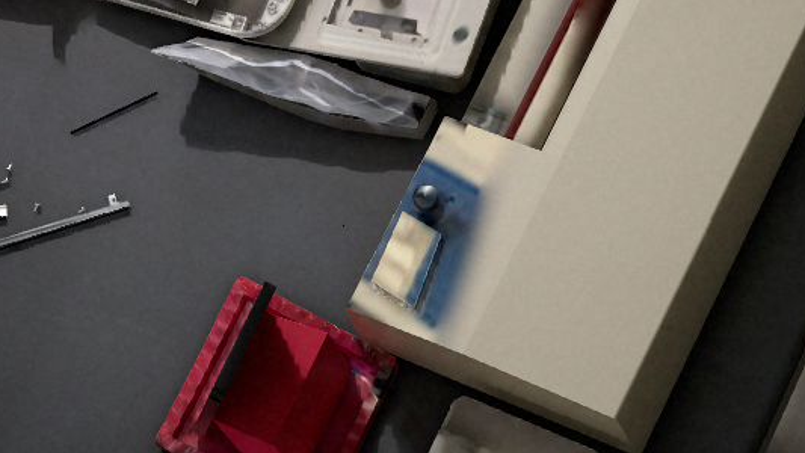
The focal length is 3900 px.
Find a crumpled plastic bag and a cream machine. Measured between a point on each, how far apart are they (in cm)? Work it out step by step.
Crumpled plastic bag: pixel (277, 80), depth ≈ 247.4 cm
Cream machine: pixel (613, 245), depth ≈ 233.1 cm
Gap in the image plane ≈ 22.9 cm
Depth gap = 247.4 − 233.1 = 14.3 cm
Straight-line distance = √(gap in the image plane² + depth gap²) = √(22.9² + 14.3²) = 27.0 cm
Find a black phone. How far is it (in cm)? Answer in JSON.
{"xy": [237, 346], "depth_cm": 227.9}
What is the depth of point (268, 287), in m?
2.29
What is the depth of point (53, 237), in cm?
249.7
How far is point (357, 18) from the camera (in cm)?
247.2
